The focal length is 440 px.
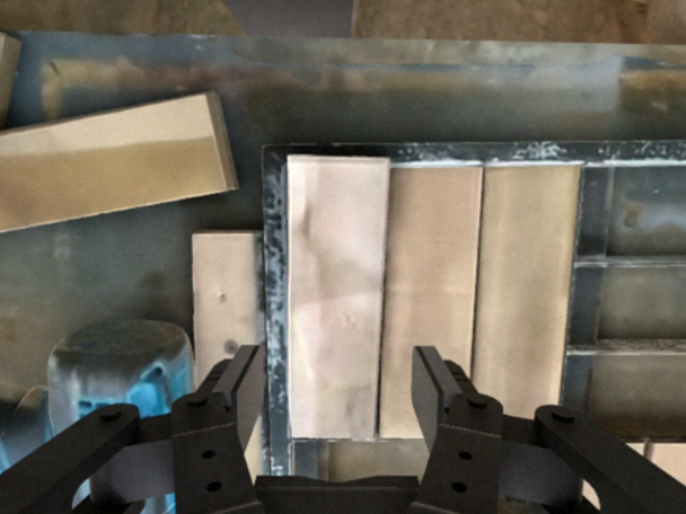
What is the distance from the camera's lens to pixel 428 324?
0.737ft

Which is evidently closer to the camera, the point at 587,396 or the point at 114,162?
the point at 114,162

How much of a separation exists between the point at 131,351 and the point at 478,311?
165 mm

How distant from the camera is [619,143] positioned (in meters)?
0.209

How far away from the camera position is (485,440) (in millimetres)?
85

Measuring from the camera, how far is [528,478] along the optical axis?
0.334 feet

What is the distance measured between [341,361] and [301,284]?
0.045 metres

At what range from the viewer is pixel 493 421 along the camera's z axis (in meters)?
0.101

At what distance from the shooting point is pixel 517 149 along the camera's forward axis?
0.683 ft

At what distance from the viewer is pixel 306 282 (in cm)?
21.2

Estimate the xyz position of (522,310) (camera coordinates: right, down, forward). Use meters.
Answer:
(0.091, 0.027, 0.224)

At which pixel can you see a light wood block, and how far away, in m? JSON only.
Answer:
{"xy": [333, 233], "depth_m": 0.206}

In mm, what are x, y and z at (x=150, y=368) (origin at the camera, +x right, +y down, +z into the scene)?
(-83, 48, 189)

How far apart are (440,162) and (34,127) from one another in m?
0.198

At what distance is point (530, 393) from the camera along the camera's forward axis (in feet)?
0.761

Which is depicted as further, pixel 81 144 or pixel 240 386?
pixel 81 144

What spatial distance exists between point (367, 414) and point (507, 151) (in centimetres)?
15.0

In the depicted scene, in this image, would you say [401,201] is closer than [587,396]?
Yes
